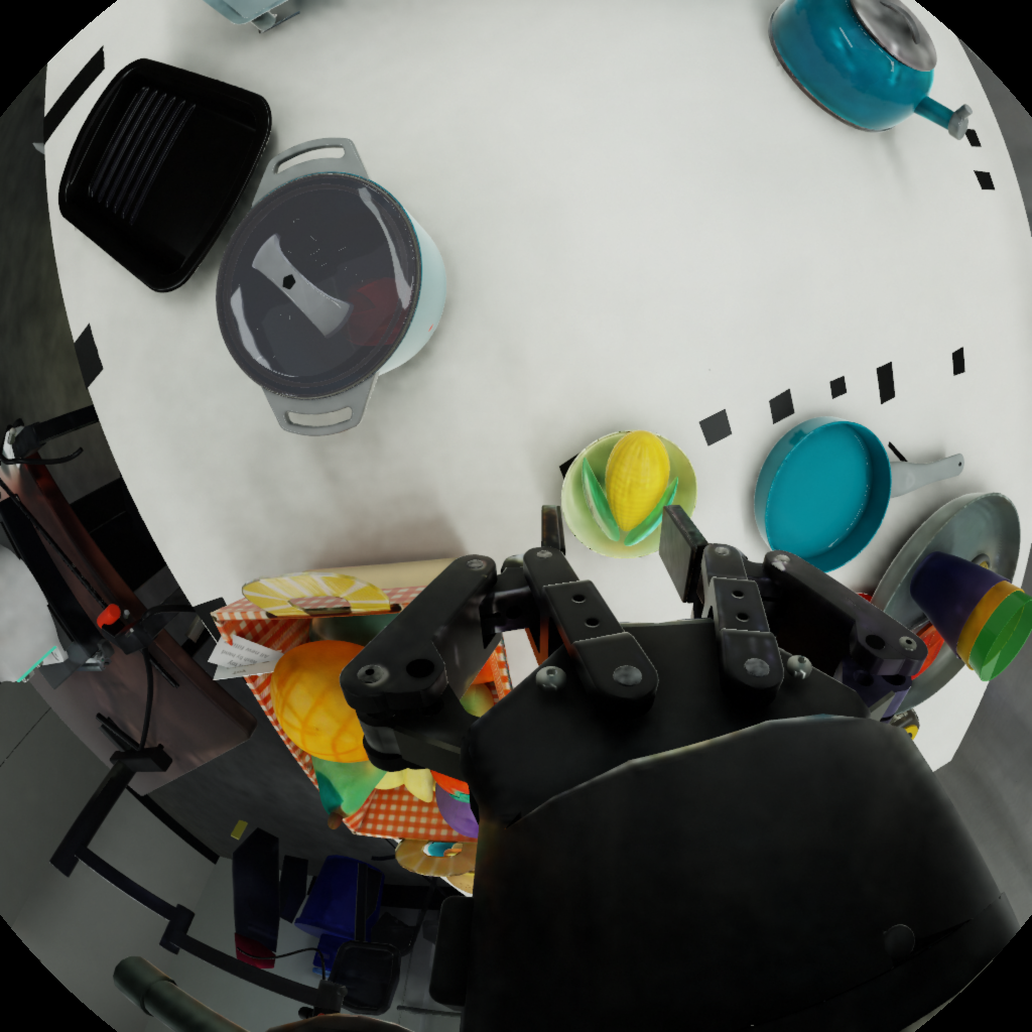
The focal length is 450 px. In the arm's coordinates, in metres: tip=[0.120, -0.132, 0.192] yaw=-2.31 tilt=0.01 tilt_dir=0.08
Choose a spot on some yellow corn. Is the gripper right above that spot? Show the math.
Yellow corn: at (646, 498)
Where the gripper would land: (586, 455)
Offset right in the image ≈ 0.027 m
Offset up in the image ≈ -0.010 m
Image right, in the arm's axes = (cos(yaw), sin(yaw)) = (cos(-2.31), sin(-2.31)) = (-0.674, -0.739)
Image up, in the arm's axes = (-sin(yaw), cos(yaw)) = (0.739, -0.674)
Move = offset right · image right + offset up · image up = 0.027 · (-0.674, -0.739) + (-0.010) · (0.739, -0.674) = (-0.026, -0.013) m
Goal = tip + move = (0.120, -0.132) + (-0.026, -0.013) = (0.094, -0.145) m
Length of the move = √((-0.026)² + (-0.013)²) = 0.029 m
Lined up (within 0.02 m)? 0.029 ≥ 0.02, so no
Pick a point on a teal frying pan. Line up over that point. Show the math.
Teal frying pan: at (829, 482)
Where the gripper would land: (586, 455)
Offset right in the image ≈ 0.187 m
Offset up in the image ≈ -0.018 m
Image right, in the arm's axes = (cos(yaw), sin(yaw)) = (cos(-2.31), sin(-2.31)) = (-0.674, -0.739)
Image up, in the arm's axes = (-sin(yaw), cos(yaw)) = (0.739, -0.674)
Move = offset right · image right + offset up · image up = 0.187 · (-0.674, -0.739) + (-0.018) · (0.739, -0.674) = (-0.139, -0.126) m
Goal = tip + move = (0.120, -0.132) + (-0.139, -0.126) = (-0.019, -0.258) m
Length of the move = √((-0.139)² + (-0.126)²) = 0.188 m
Lined up already (within 0.02 m)? 0.188 ≥ 0.02, so no
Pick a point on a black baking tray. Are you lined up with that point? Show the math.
Black baking tray: at (157, 168)
Where the gripper would land: (586, 455)
Offset right in the image ≈ -0.320 m
Offset up in the image ≈ 0.253 m
Image right, in the arm's axes = (cos(yaw), sin(yaw)) = (cos(-2.31), sin(-2.31)) = (-0.674, -0.739)
Image up, in the arm's axes = (-sin(yaw), cos(yaw)) = (0.739, -0.674)
Move = offset right · image right + offset up · image up = -0.320 · (-0.674, -0.739) + 0.253 · (0.739, -0.674) = (0.403, 0.066) m
Goal = tip + move = (0.120, -0.132) + (0.403, 0.066) = (0.523, -0.066) m
Length of the move = √(0.403² + 0.066²) = 0.408 m
Lined up (within 0.02 m)? 0.408 ≥ 0.02, so no
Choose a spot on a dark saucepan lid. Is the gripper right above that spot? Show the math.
Dark saucepan lid: at (315, 317)
Where the gripper would land: (586, 455)
Offset right in the image ≈ -0.123 m
Offset up in the image ≈ 0.087 m
Image right, in the arm's axes = (cos(yaw), sin(yaw)) = (cos(-2.31), sin(-2.31)) = (-0.674, -0.739)
Image up, in the arm's axes = (-sin(yaw), cos(yaw)) = (0.739, -0.674)
Move = offset right · image right + offset up · image up = -0.123 · (-0.674, -0.739) + 0.087 · (0.739, -0.674) = (0.147, 0.032) m
Goal = tip + move = (0.120, -0.132) + (0.147, 0.032) = (0.267, -0.100) m
Length of the move = √(0.147² + 0.032²) = 0.150 m
Lined up (within 0.02 m)? 0.150 ≥ 0.02, so no
